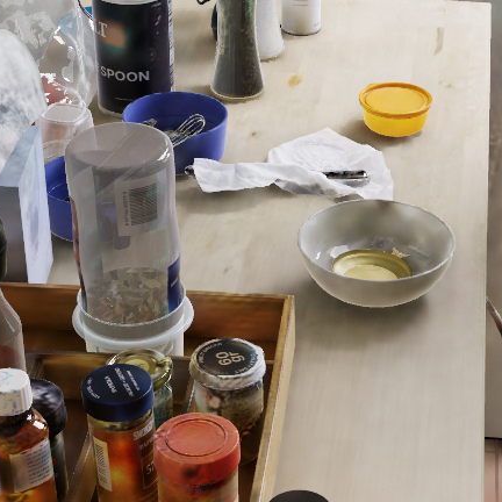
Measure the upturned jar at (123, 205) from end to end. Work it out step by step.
Actual size ≈ 15.7 cm
Edges: (116, 122), (133, 323)
Apparent size = √((133 − 116)² + (323 − 122)²) = 202 px
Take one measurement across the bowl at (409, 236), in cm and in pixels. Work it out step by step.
Actual size ≈ 13.7 cm
Edges: (300, 252), (454, 252)
Apparent size = 454 − 300 = 154 px
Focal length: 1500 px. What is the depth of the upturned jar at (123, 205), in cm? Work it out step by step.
Distance = focal length × actual size / apparent size = 1500 × 15.7 / 202 = 116.6 cm
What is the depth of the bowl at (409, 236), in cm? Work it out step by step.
Distance = focal length × actual size / apparent size = 1500 × 13.7 / 154 = 133.4 cm
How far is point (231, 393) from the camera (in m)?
1.097
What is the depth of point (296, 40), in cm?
184.4
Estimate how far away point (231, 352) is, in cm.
111.4
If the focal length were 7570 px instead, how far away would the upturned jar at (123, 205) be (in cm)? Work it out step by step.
Distance = focal length × actual size / apparent size = 7570 × 15.7 / 202 = 588.4 cm
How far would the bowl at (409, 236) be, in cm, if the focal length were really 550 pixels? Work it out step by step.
Distance = focal length × actual size / apparent size = 550 × 13.7 / 154 = 48.9 cm
